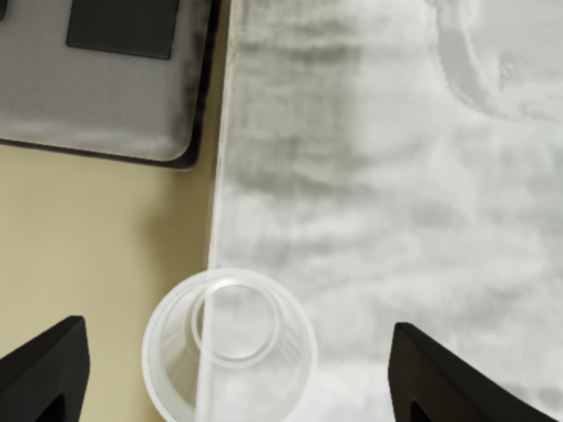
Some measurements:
### how far should the hand go to the side and up or down to be in front of the clear cup seen at 246,388
[A] right by 0.1 cm, up by 5.6 cm
[B] right by 0.1 cm, down by 5.6 cm
[B]

### remaining end effector advance to the clear cup seen at 246,388?
[A] 4.3 cm
[B] 2.8 cm
[A]

